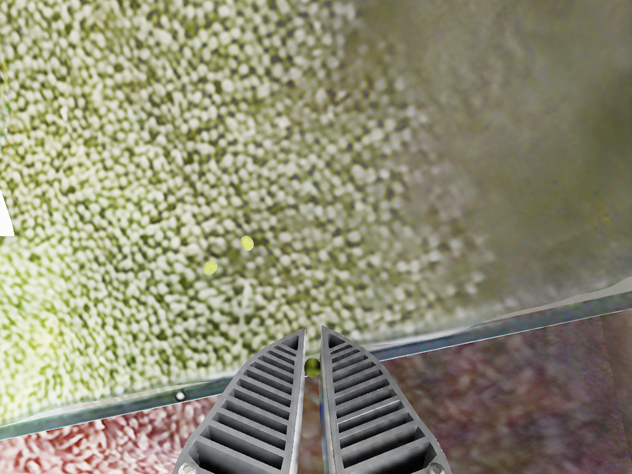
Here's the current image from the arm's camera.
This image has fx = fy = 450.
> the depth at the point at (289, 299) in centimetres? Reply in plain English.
From the viewpoint of this photo, the point at (289, 299) is 18.2 cm away.
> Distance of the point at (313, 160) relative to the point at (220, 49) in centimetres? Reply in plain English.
The point at (220, 49) and the point at (313, 160) are 5.2 cm apart.
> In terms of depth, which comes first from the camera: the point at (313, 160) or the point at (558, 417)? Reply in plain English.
Of the point at (313, 160) and the point at (558, 417), the lower depth value goes to the point at (313, 160).
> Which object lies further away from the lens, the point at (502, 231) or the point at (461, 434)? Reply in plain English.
When the point at (502, 231) and the point at (461, 434) are compared by camera distance, the farther is the point at (461, 434).
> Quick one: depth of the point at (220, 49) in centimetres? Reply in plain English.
In camera coordinates, the point at (220, 49) has a depth of 16.3 cm.
